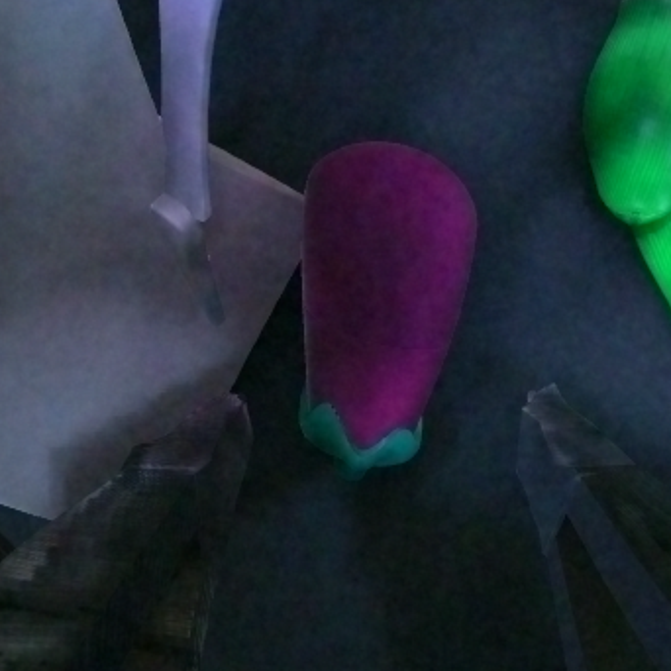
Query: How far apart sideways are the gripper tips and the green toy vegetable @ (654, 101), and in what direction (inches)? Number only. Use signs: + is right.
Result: 2.2
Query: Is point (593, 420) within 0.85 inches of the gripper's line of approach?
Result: Nope
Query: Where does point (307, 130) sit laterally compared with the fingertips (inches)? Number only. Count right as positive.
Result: -0.7
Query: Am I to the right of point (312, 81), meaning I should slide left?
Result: Yep
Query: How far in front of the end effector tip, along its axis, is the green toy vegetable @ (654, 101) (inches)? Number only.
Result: 1.6
